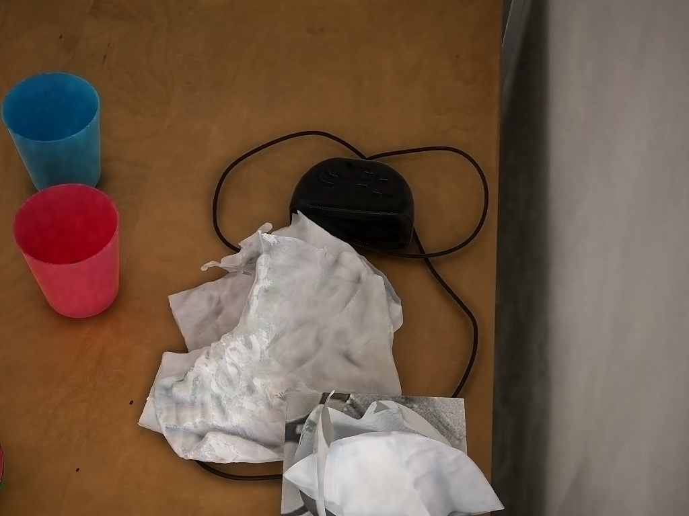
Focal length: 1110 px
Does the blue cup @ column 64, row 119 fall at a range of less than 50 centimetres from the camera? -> No.
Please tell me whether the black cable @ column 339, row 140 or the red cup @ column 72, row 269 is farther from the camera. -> The black cable is deeper.
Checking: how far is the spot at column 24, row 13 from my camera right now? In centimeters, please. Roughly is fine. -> Its depth is about 105 centimetres.
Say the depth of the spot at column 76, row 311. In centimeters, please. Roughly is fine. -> It's 84 centimetres away.
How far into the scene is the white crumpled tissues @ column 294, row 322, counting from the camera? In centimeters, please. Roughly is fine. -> Depth: 79 centimetres.
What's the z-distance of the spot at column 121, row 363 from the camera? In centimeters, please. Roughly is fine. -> It's about 83 centimetres away.
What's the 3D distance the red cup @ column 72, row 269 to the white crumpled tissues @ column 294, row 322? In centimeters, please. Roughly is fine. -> About 16 centimetres, straight-line.
